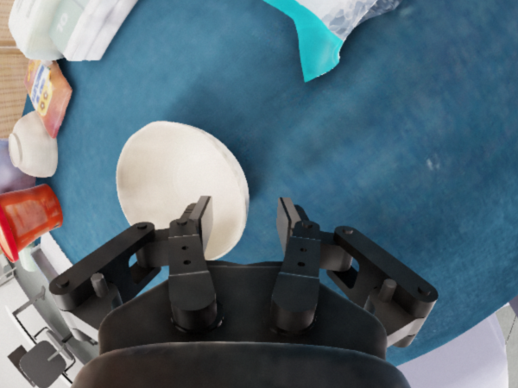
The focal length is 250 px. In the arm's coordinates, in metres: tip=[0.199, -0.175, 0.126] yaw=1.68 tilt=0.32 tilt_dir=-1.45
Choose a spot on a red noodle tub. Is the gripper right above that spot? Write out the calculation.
Red noodle tub: at (27, 208)
Spot straight below the gripper: (268, 185)
Offset right in the image ≈ -0.353 m
Offset up in the image ≈ -0.058 m
Image right, in the arm's axes = (cos(yaw), sin(yaw)) = (cos(1.68), sin(1.68)) = (-0.109, 0.994)
Image up, in the arm's axes = (-sin(yaw), cos(yaw)) = (-0.994, -0.109)
Move = offset right × image right + offset up × image up = -0.353 × (-0.109, 0.994) + (-0.058) × (-0.994, -0.109) = (0.096, -0.345) m
Goal = tip + move = (0.199, -0.175) + (0.096, -0.345) = (0.295, -0.520) m
Length of the move = √(0.096² + (-0.345)²) = 0.358 m
Lined up (within 0.02 m)? 0.358 ≥ 0.02, so no
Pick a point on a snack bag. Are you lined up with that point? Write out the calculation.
Snack bag: at (48, 95)
Spot straight below the gripper: (268, 185)
Offset right in the image ≈ -0.295 m
Offset up in the image ≈ 0.102 m
Image right, in the arm's axes = (cos(yaw), sin(yaw)) = (cos(1.68), sin(1.68)) = (-0.109, 0.994)
Image up, in the arm's axes = (-sin(yaw), cos(yaw)) = (-0.994, -0.109)
Move = offset right × image right + offset up × image up = -0.295 × (-0.109, 0.994) + 0.102 × (-0.994, -0.109) = (-0.069, -0.304) m
Goal = tip + move = (0.199, -0.175) + (-0.069, -0.304) = (0.130, -0.479) m
Length of the move = √((-0.069)² + (-0.304)²) = 0.312 m
Lined up (within 0.02 m)? 0.312 ≥ 0.02, so no
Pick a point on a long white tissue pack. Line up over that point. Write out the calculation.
Long white tissue pack: at (41, 2)
Spot straight below the gripper: (268, 185)
Offset right in the image ≈ -0.234 m
Offset up in the image ≈ 0.207 m
Image right, in the arm's axes = (cos(yaw), sin(yaw)) = (cos(1.68), sin(1.68)) = (-0.109, 0.994)
Image up, in the arm's axes = (-sin(yaw), cos(yaw)) = (-0.994, -0.109)
Move = offset right × image right + offset up × image up = -0.234 × (-0.109, 0.994) + 0.207 × (-0.994, -0.109) = (-0.180, -0.255) m
Goal = tip + move = (0.199, -0.175) + (-0.180, -0.255) = (0.019, -0.430) m
Length of the move = √((-0.180)² + (-0.255)²) = 0.312 m
Lined up to begin with (within 0.02 m)? 0.312 ≥ 0.02, so no
